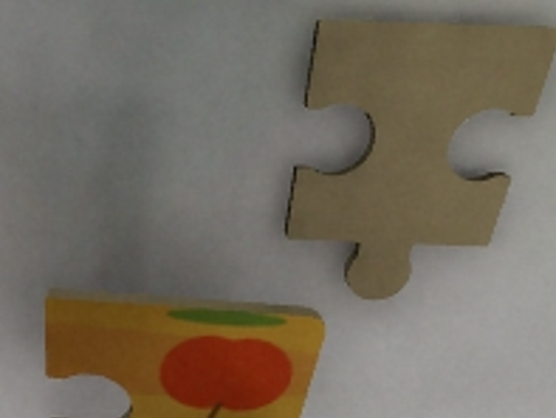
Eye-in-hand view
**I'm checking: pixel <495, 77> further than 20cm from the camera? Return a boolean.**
False

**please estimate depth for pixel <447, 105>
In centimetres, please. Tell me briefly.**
Estimated at 10.8cm.

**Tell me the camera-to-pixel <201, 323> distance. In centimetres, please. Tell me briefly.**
Its depth is about 7.5cm.

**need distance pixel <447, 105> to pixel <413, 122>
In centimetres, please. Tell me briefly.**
My estimate is 0.6cm.

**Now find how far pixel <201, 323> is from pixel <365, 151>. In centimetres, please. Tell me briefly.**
About 5.3cm apart.

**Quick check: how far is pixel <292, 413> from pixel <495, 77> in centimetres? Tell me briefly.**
The distance is about 7.1cm.

